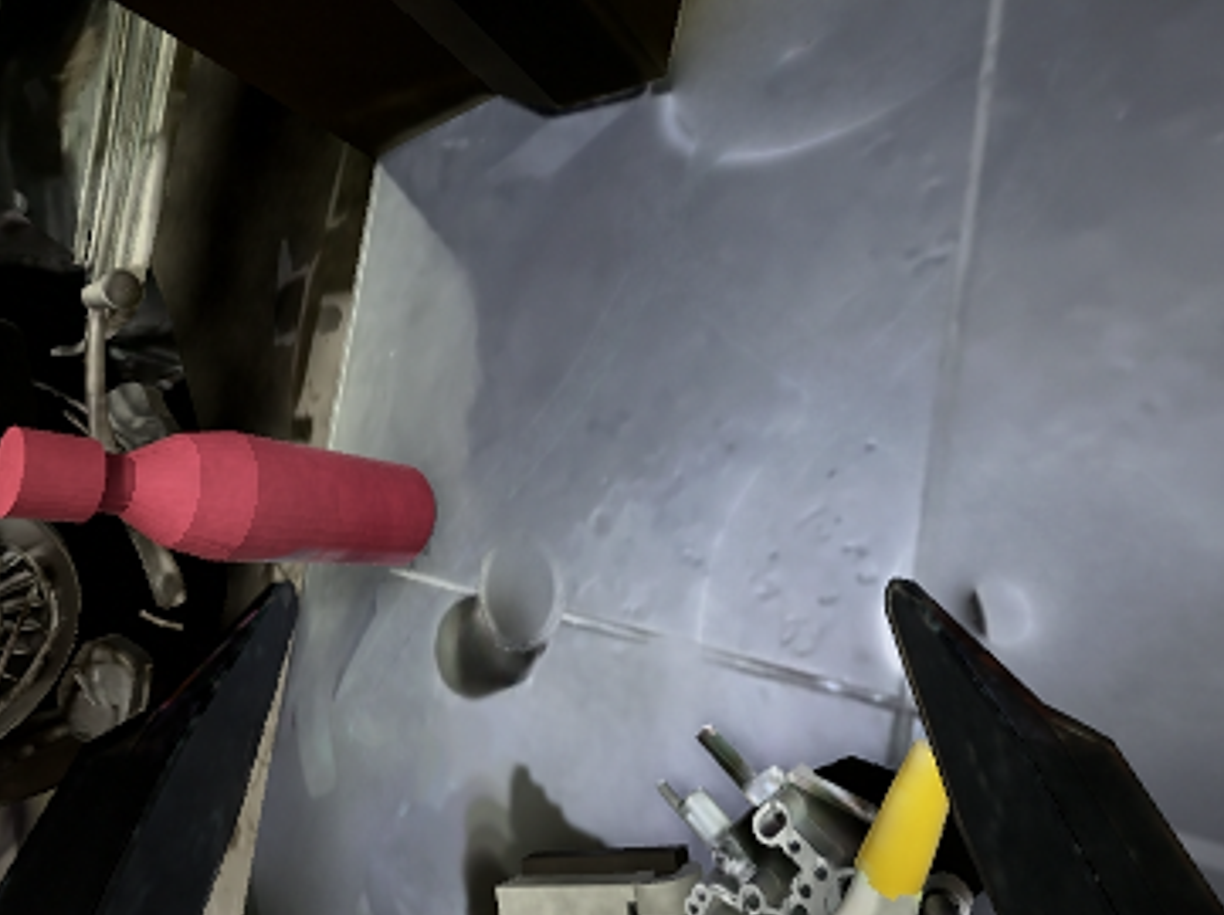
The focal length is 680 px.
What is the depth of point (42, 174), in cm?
57.3
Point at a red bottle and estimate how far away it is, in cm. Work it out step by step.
Pixel: (252, 496)
Edge pixels: (105, 474), (433, 532)
Size in pixels = √((433 - 105)² + (532 - 474)²) = 333 px
True size ≈ 17.7 cm
Distance from the camera = focal length × true size / size in pixels = 680 × 17.7 / 333 = 36.1 cm
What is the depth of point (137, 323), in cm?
65.5
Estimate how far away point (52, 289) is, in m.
0.61
